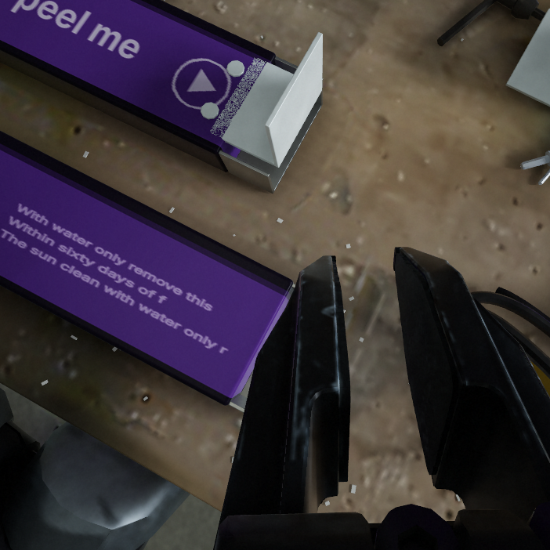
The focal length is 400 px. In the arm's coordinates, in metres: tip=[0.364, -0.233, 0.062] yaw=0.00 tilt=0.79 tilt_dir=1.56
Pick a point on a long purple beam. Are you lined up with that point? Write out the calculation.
Long purple beam: at (82, 52)
Going straight down, the gripper lands at: (343, 291)
Gap right in the picture ≈ -0.114 m
Gap up in the picture ≈ 0.105 m
Picture right, in the arm's axes = (cos(yaw), sin(yaw)) = (cos(0.00), sin(0.00)) = (1.000, 0.000)
Picture up, in the arm's axes = (-sin(yaw), cos(yaw)) = (0.000, 1.000)
Move = gap right × picture right + gap up × picture up = -0.114 × (1.000, 0.000) + 0.105 × (0.000, 1.000) = (-0.114, 0.105) m
Target = tip + move = (0.364, -0.233) + (-0.114, 0.105) = (0.250, -0.128) m
Distance to move = √((-0.114)² + 0.105²) = 0.155 m
Lined up (within 0.02 m)? 0.155 ≥ 0.02, so no
